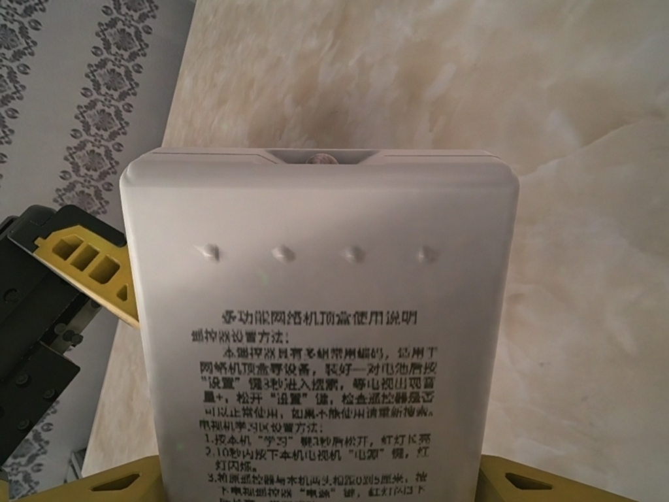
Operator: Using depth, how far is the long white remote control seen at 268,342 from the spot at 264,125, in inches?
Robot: It's about 16.6in.
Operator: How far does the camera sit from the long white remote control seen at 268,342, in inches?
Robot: Estimated at 2.5in.
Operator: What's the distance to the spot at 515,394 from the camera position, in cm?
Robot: 22.1cm.
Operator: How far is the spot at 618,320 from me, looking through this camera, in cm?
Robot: Somewhere near 19.5cm.
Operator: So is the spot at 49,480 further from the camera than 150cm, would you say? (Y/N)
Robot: N
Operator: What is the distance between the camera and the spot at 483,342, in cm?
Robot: About 6.4cm from the camera.
